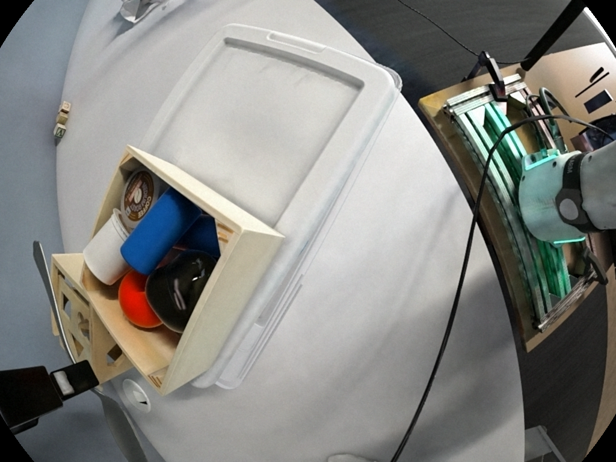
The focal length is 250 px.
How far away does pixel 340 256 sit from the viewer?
295 millimetres

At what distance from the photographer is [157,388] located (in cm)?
12.0

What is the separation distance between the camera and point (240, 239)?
0.381 ft

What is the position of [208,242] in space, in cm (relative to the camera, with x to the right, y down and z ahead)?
(-6.5, 0.7, 15.2)

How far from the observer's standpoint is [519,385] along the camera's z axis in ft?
0.784

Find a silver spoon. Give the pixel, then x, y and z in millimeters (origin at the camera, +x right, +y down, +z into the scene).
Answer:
(117, 416), at (-154, 150, 116)

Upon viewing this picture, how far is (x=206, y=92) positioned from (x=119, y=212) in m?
0.137

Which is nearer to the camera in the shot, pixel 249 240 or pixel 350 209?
pixel 249 240

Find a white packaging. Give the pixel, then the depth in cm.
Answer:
(132, 14), 38.3 cm

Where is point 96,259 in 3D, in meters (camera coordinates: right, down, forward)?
(-0.154, 0.021, 0.133)

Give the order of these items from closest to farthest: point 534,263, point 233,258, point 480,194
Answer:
point 233,258
point 480,194
point 534,263

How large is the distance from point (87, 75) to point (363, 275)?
914 mm

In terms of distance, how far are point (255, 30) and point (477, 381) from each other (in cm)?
52.1

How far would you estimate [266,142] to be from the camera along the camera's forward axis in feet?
0.610

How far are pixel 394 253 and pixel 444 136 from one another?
0.930 ft

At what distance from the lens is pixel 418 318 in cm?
27.6

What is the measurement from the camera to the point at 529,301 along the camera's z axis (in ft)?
1.130

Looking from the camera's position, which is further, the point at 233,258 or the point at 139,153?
the point at 139,153

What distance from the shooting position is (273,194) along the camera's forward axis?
18.4 cm
